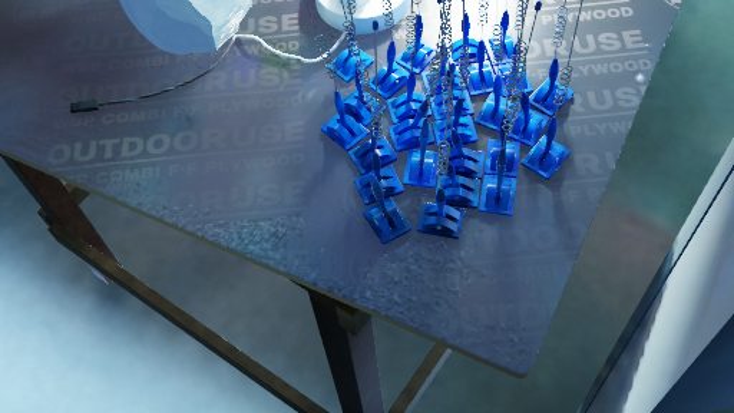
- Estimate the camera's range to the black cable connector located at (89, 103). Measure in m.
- Depth: 0.93 m.
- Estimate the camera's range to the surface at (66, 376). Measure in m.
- Depth: 1.62 m.
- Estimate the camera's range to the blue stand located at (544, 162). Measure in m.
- Depth: 0.84 m.
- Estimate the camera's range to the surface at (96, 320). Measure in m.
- Depth: 1.68 m.
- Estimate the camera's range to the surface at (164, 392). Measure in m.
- Depth: 1.59 m.
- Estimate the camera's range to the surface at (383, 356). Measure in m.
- Depth: 1.61 m.
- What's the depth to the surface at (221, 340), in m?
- I'd say 1.37 m.
